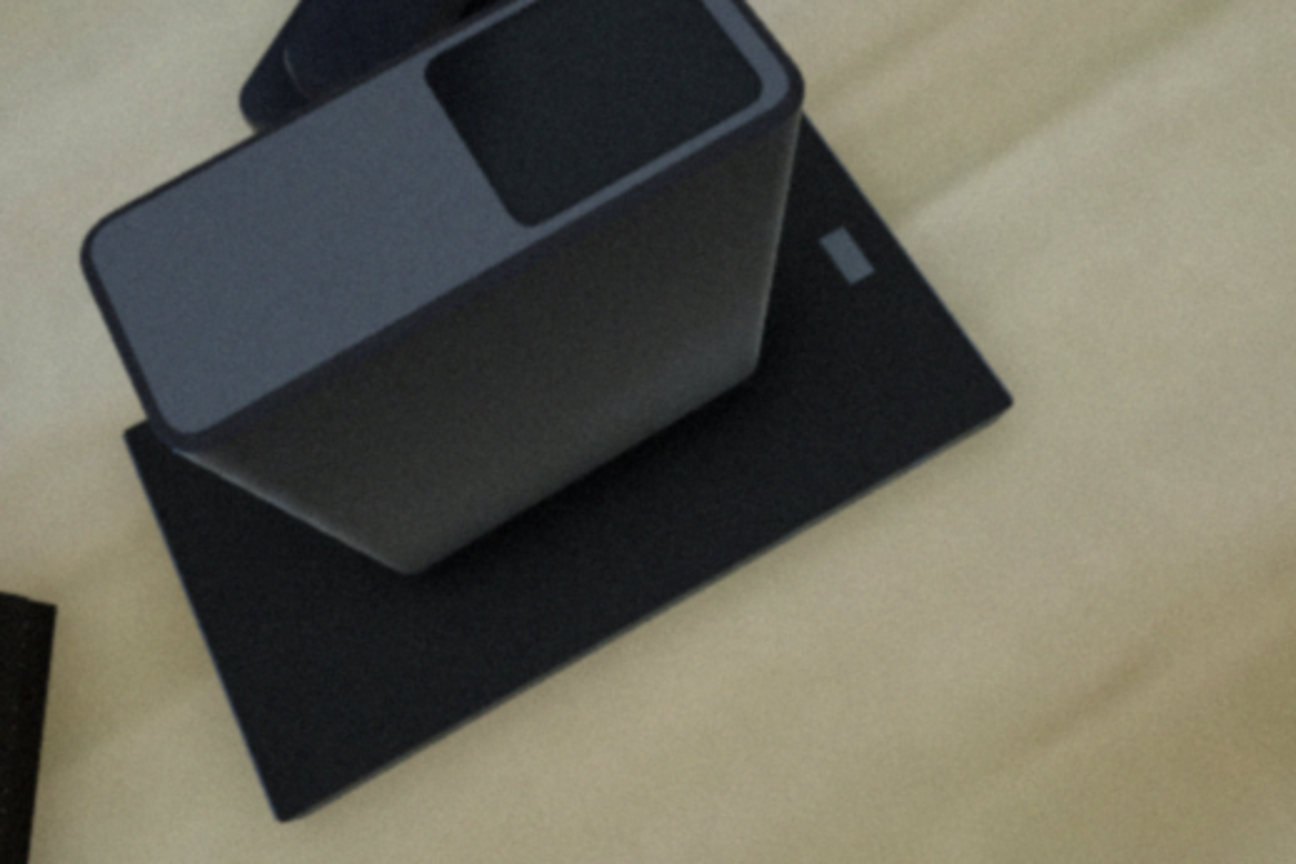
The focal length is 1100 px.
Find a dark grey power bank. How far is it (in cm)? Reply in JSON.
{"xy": [548, 333], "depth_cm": 14.6}
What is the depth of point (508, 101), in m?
0.132
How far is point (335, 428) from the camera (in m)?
0.135
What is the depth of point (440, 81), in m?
0.134
